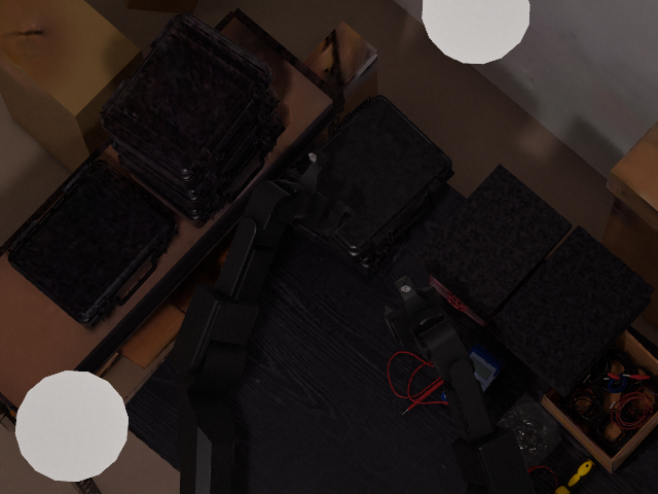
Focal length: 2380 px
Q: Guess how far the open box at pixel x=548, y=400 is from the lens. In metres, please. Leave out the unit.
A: 4.54
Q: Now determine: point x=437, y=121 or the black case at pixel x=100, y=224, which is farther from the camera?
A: point x=437, y=121
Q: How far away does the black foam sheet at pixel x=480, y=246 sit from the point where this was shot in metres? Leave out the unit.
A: 4.58
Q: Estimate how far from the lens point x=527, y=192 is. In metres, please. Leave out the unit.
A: 4.61
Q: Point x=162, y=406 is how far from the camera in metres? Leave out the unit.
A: 4.68
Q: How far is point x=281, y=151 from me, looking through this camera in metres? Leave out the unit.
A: 4.74
